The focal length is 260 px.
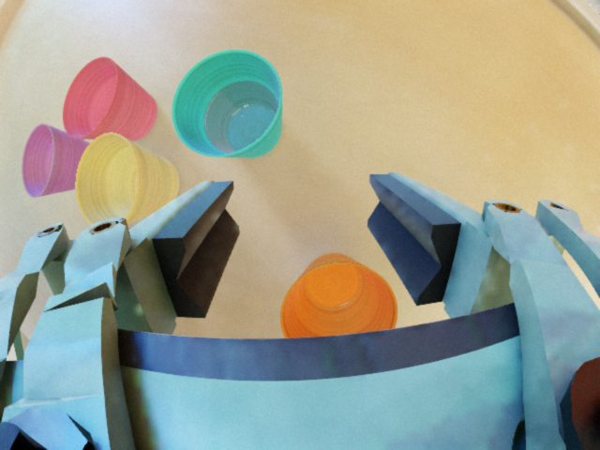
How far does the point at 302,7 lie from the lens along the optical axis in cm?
21.6

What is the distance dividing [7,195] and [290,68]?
0.548m

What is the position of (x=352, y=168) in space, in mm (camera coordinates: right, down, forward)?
(48, -51, 232)

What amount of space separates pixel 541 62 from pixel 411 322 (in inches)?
15.03

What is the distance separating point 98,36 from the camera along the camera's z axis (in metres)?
0.232

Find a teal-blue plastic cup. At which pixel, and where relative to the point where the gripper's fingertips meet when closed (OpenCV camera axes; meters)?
[216,100], offset (-0.069, -0.092, 0.089)

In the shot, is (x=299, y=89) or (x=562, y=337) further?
(x=299, y=89)

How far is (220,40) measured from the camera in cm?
22.6

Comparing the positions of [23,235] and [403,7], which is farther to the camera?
[23,235]

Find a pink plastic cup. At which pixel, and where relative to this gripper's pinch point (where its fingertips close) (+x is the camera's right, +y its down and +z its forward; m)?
(122, 102), offset (-0.149, -0.093, 0.067)

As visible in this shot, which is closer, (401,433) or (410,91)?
(401,433)

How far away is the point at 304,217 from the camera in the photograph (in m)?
0.239

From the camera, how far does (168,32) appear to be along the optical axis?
0.746 feet

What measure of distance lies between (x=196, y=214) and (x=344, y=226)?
188 mm

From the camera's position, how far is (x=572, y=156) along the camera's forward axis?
20.8 centimetres

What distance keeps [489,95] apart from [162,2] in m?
0.412

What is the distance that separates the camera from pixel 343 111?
22.7 cm

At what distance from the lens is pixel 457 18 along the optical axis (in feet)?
0.668

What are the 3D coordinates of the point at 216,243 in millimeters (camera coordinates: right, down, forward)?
(-26, 6, 79)
